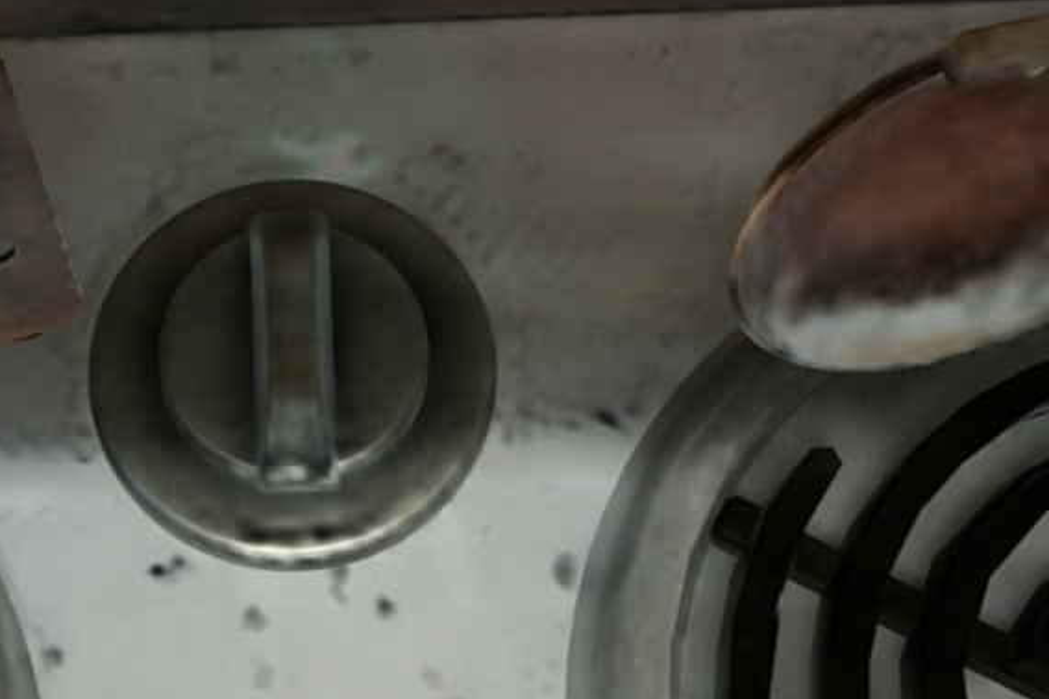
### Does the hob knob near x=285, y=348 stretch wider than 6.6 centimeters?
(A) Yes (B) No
(B)

